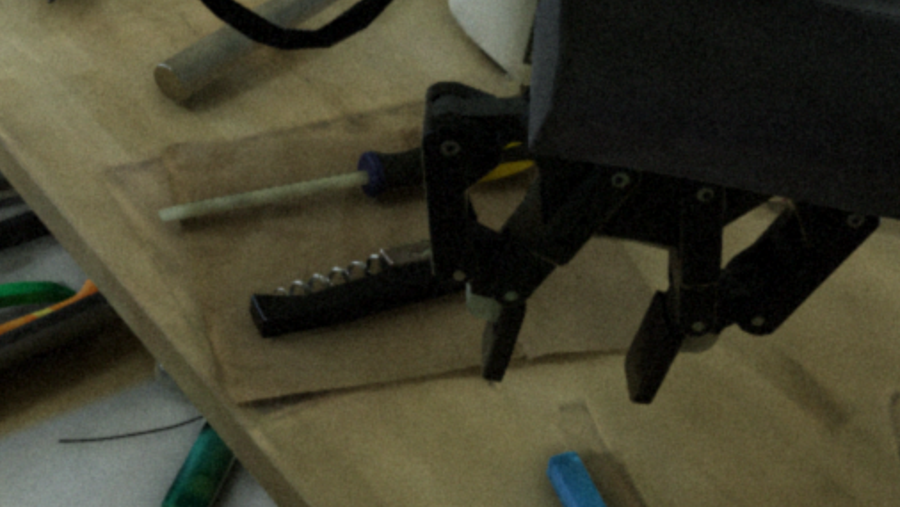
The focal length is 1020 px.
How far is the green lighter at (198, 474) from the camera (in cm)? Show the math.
Physical size ≈ 2.5 cm
Endpoints: (181, 466), (220, 485)
Size in the image = √((220 − 181)² + (485 − 466)²) = 43 px
Distance = focal length × physical size ÷ size in the image = 1020 × 2.5 ÷ 43 = 59.3 cm
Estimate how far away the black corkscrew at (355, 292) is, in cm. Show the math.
Physical size ≈ 2.5 cm
Endpoints: (348, 266), (362, 318)
Size in the image = √((362 − 348)² + (318 − 266)²) = 54 px
Distance = focal length × physical size ÷ size in the image = 1020 × 2.5 ÷ 54 = 47.2 cm
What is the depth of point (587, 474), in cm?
38.9
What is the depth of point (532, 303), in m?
0.465
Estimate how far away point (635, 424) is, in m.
0.429
